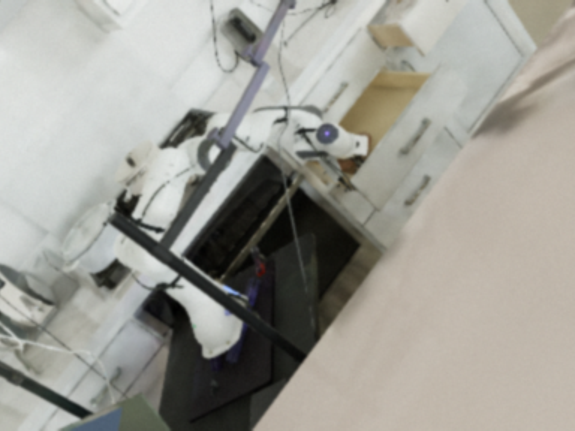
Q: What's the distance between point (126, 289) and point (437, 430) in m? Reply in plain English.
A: Taking depth into account, point (126, 289) and point (437, 430) are 1.37 m apart.
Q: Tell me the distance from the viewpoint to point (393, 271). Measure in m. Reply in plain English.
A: The camera is separated from point (393, 271) by 1.32 m.
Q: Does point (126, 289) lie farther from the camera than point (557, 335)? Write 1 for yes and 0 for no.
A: 1
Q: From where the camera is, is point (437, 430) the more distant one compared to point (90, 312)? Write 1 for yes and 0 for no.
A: 0
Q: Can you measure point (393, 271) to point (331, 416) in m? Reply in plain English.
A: The vector from point (393, 271) to point (331, 416) has a length of 0.32 m.
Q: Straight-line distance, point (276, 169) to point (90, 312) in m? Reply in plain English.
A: Going straight from point (276, 169) to point (90, 312) covers 0.82 m.
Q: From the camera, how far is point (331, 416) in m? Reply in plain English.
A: The depth at point (331, 416) is 1.19 m.
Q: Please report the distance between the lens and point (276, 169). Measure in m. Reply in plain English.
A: Point (276, 169) has a depth from the camera of 2.30 m.
